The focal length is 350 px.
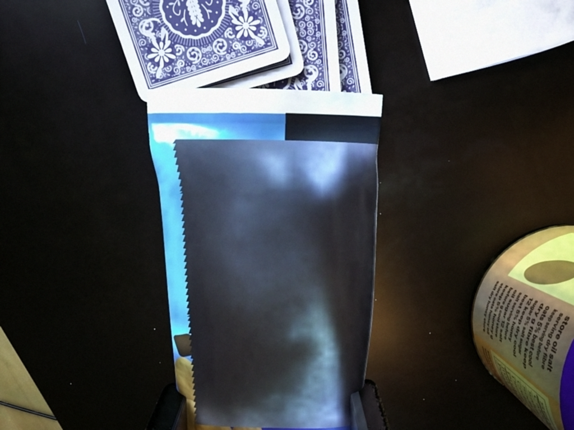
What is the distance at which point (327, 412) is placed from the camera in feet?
0.26

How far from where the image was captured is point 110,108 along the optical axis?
15.3 centimetres

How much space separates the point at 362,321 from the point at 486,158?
117 millimetres

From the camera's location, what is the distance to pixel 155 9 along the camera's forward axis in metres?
0.14

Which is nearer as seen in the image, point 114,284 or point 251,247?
point 251,247

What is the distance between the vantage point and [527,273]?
0.14m

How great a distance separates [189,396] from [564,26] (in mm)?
194

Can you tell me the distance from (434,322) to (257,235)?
12.6 centimetres

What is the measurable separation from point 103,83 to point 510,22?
0.571ft

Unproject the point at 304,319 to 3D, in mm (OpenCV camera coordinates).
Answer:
(4, 23, 76)

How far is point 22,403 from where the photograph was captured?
956 mm

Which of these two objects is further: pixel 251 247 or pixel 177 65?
pixel 177 65

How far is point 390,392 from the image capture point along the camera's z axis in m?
0.17

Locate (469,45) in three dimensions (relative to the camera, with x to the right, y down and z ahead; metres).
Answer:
(0.077, -0.072, 0.149)

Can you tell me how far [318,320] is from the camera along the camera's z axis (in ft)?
0.25

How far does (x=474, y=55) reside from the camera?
0.15 meters

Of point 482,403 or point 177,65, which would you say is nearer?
point 177,65
